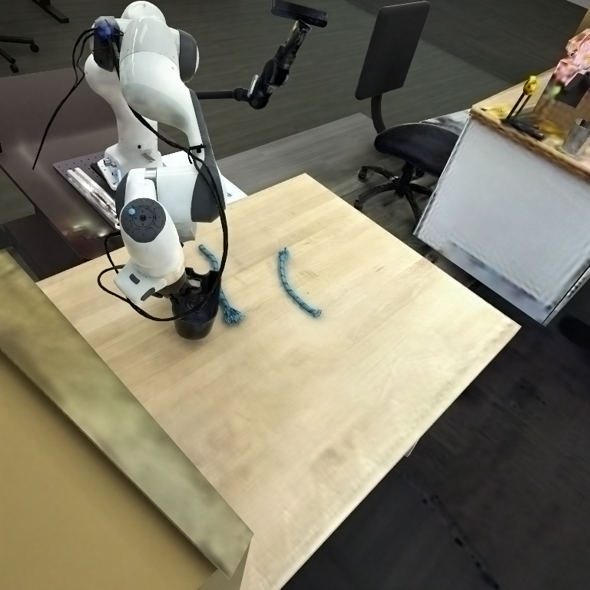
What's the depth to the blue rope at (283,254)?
1.37m
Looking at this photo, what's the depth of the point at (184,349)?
1.11m
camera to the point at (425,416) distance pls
1.12m
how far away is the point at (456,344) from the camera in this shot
1.28m
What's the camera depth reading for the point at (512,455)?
2.12m
